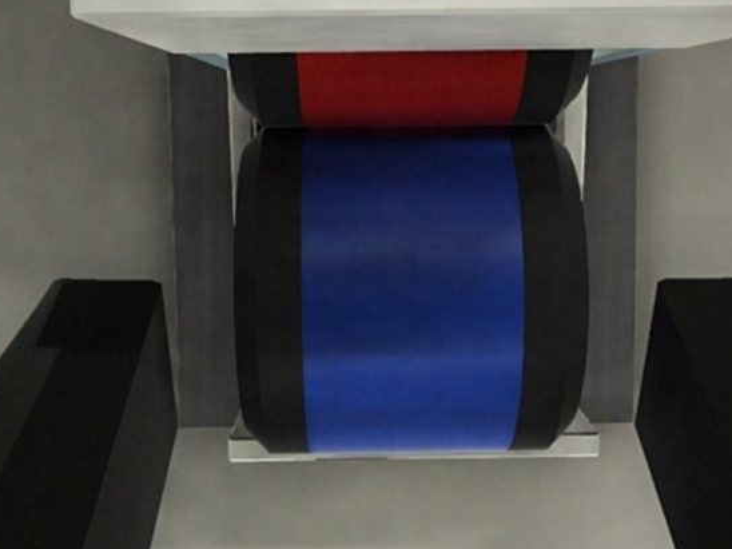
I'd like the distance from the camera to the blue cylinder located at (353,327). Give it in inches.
The blue cylinder located at (353,327) sits about 4.2 inches away.
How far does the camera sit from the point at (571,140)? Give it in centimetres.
Around 13.7 centimetres.
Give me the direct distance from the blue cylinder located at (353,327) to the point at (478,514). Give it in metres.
About 0.068 metres apart.
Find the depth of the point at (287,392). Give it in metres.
Estimated at 0.111 metres.
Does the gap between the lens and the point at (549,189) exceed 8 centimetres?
yep
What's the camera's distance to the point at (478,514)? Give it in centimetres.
Looks like 16.5 centimetres.
